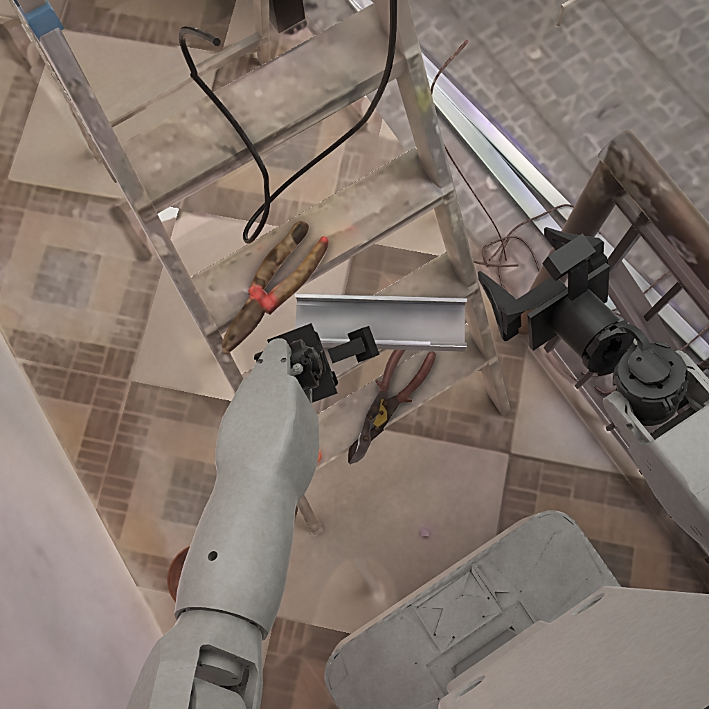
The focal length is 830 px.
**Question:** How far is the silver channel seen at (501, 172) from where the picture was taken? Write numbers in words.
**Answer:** Six feet.

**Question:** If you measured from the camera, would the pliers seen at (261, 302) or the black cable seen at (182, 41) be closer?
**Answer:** The black cable.

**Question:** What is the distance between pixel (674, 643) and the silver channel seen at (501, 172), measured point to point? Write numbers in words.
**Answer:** Five feet.

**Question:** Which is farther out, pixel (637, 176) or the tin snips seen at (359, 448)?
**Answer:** The tin snips seen at (359, 448).

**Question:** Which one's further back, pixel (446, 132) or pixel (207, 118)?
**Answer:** Pixel (446, 132).

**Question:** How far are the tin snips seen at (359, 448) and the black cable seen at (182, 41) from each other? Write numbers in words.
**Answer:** Three feet.

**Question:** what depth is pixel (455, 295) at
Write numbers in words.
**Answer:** Four feet.

